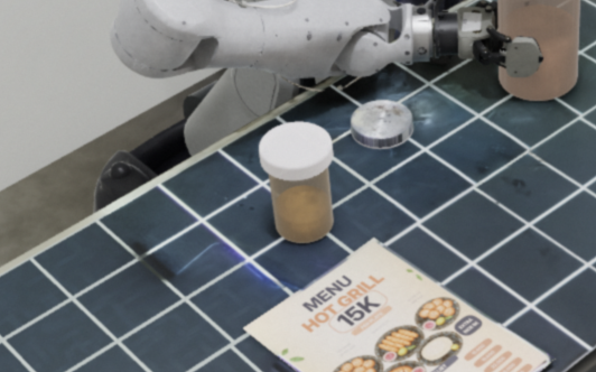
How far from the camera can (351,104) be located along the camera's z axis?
2066 mm

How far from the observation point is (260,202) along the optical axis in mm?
1933

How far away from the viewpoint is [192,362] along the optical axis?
1736 mm

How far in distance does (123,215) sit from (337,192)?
0.909 feet

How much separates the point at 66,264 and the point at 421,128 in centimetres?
50.7

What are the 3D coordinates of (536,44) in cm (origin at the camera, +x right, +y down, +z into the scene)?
(31.2, -18.6, 196.1)

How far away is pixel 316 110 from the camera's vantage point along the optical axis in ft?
6.769

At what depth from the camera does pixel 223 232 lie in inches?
74.65

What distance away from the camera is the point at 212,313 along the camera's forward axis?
1792 millimetres

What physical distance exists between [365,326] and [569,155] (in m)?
0.397

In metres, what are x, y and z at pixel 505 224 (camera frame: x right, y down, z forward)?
(0.260, 0.048, 1.861)

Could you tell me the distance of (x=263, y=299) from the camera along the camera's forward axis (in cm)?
180.1

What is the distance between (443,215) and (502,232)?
0.081 meters

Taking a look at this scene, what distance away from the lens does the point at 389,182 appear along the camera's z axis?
1940mm

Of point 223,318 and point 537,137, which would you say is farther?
point 537,137
